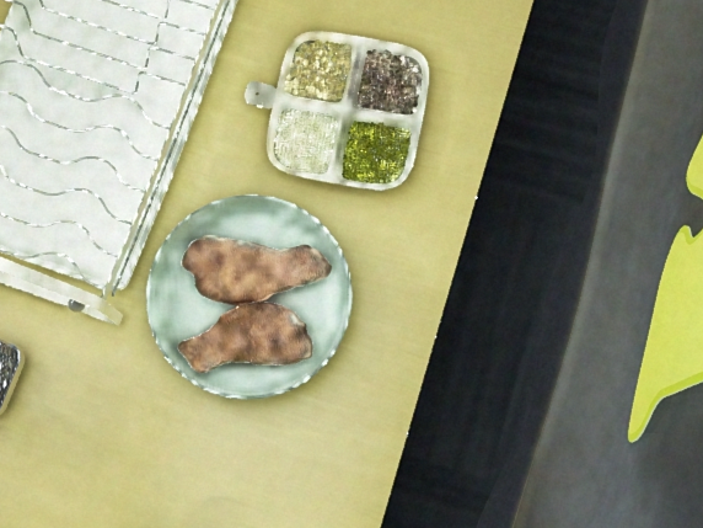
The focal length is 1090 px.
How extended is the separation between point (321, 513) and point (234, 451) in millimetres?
108

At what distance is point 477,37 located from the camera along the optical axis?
1186 millimetres

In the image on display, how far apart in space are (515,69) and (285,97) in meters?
0.92

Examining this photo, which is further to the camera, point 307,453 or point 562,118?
point 562,118

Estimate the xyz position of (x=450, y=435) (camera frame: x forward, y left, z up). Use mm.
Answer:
(1830, -166, -287)

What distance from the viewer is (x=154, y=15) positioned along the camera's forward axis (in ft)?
3.76

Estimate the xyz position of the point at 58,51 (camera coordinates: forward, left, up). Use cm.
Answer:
(117.9, 31.9, 23.1)

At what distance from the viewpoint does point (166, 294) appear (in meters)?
1.12

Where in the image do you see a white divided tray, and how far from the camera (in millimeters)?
[326, 101], 1160 millimeters

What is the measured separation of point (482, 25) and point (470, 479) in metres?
0.88

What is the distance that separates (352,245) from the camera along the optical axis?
1.14 meters

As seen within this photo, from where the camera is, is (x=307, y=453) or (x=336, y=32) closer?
(x=307, y=453)

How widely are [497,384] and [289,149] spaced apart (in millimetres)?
834

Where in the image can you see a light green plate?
(164, 297)

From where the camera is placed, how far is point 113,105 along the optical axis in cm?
116.6

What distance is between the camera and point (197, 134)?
45.86 inches

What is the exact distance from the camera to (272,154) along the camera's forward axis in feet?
3.73

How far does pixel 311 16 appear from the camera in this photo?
119.4cm

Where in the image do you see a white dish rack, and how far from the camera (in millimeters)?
(73, 293), 1016 millimeters

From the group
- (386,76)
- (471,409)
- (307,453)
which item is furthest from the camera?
(471,409)
